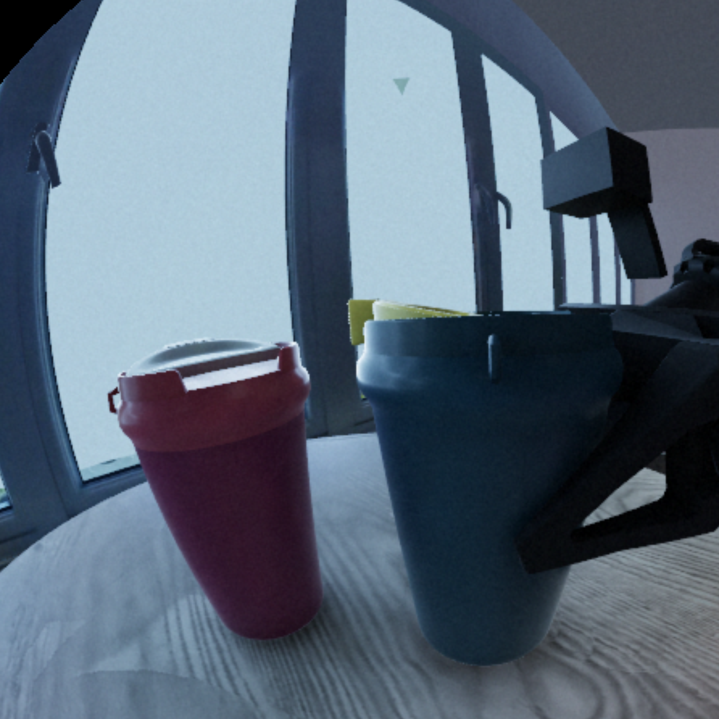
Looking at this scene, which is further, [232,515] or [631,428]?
[232,515]

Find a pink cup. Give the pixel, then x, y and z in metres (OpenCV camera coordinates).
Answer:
[268, 518], at (-0.037, 0.060, 0.129)

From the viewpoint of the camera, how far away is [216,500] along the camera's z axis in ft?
0.388

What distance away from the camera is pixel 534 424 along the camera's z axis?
0.249ft

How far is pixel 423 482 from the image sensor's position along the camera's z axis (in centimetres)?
9.3

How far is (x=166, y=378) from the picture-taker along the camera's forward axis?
109mm

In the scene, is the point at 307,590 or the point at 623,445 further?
the point at 307,590

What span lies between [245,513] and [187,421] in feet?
0.137

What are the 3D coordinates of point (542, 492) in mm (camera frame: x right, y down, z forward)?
(46, 34, 80)

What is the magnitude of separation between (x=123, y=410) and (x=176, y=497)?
38 mm

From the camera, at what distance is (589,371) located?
0.073 metres

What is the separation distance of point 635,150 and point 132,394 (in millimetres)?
198

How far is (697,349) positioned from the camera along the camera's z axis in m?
0.069

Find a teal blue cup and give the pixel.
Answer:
(460, 563)

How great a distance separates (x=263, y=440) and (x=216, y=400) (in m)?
0.024

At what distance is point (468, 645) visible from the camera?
99mm

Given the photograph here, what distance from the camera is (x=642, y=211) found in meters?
0.104

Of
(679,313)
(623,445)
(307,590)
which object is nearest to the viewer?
(623,445)

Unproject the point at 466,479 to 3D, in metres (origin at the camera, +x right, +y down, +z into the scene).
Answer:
(0.026, 0.030, 0.084)
